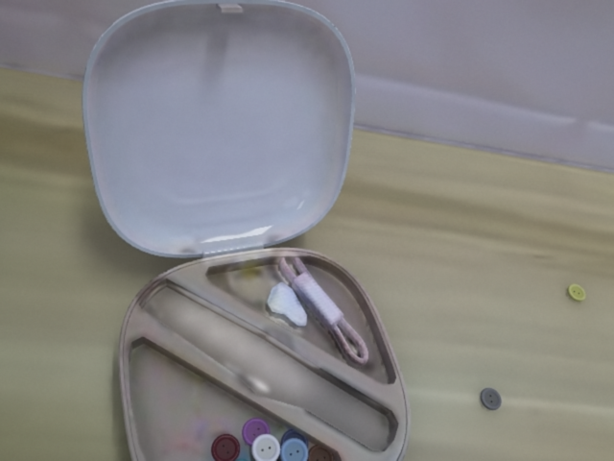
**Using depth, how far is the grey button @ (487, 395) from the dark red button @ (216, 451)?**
0.147 m.

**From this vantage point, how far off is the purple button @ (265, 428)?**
0.219 m.

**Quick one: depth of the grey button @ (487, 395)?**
0.280 m.

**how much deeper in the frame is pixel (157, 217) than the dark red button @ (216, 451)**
0.041 m.

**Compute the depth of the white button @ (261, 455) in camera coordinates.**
0.211 m.

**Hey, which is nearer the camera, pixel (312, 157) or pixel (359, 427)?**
Pixel (359, 427).

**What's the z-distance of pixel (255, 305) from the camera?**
0.250 m.

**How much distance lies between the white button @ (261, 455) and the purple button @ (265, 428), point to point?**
0.011 m.

